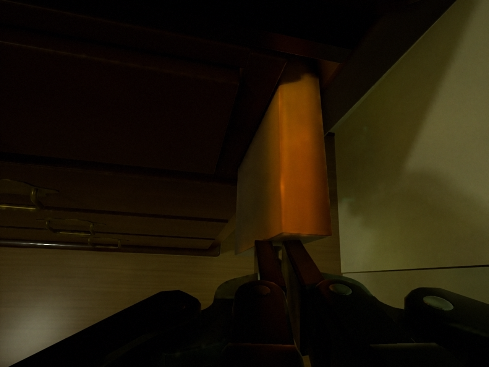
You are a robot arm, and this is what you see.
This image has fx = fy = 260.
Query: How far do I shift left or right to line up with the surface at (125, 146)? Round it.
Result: 3 inches left
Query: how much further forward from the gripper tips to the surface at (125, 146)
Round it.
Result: 2 inches
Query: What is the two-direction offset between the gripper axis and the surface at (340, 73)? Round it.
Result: 1 inch right, then 3 inches up
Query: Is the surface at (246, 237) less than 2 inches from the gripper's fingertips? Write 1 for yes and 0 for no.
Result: 1
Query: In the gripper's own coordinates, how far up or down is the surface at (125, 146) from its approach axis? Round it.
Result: 2 inches up
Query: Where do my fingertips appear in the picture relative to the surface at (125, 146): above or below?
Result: below
